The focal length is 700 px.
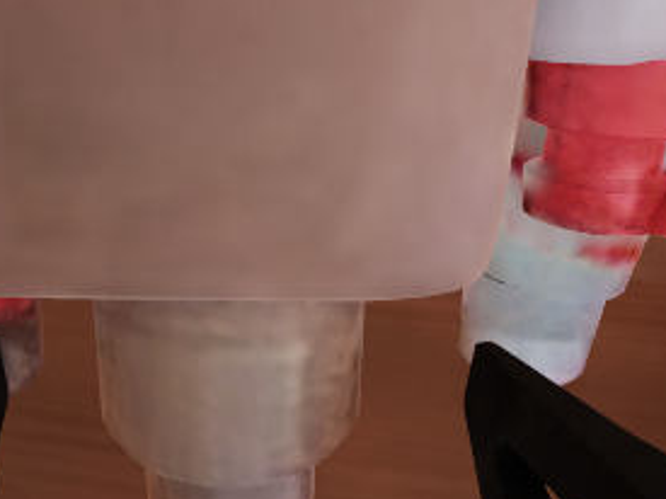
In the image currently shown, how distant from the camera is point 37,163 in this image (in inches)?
3.10

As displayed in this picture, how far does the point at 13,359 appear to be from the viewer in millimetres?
187

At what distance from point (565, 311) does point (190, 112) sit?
0.146 metres

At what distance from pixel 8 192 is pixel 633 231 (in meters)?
0.112

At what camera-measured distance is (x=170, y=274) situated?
0.281 ft

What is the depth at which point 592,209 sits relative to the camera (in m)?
0.137

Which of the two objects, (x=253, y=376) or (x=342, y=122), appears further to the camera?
(x=253, y=376)

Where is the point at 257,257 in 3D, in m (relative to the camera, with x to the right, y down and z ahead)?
(-0.009, 0.001, 0.085)

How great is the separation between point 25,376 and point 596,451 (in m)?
0.161

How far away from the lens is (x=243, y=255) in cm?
8.5

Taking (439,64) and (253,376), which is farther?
(253,376)

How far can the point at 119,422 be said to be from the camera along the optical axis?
0.109 meters

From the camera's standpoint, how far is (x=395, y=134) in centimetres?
7.9

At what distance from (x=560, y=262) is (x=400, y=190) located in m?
0.119

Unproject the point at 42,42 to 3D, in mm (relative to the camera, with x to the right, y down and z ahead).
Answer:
(-33, -23, 74)

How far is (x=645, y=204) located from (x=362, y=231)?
0.076m

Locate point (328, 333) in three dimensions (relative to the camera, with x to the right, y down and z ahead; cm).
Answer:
(-0.1, 1.2, 10.4)

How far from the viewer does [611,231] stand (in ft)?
0.457

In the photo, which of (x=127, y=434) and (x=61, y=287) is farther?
(x=127, y=434)

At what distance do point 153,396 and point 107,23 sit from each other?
0.055 meters

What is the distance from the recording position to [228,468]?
0.348 feet
